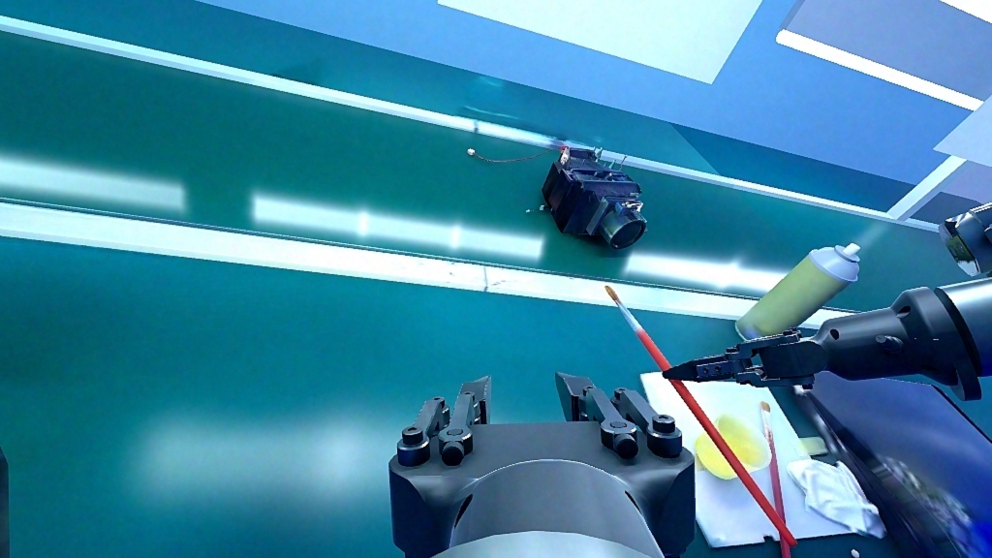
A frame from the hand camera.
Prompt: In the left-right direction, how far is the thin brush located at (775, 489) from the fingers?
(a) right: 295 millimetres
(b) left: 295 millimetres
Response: a

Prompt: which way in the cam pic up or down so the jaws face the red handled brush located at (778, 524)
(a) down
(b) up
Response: a

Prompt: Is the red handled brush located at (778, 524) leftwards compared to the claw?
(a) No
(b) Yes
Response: a

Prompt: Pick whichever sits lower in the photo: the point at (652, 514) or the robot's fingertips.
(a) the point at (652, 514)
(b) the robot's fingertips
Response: a

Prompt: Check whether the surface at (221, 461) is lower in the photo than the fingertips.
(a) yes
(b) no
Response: a

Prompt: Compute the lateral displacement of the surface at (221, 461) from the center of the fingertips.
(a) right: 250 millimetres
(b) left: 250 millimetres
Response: b

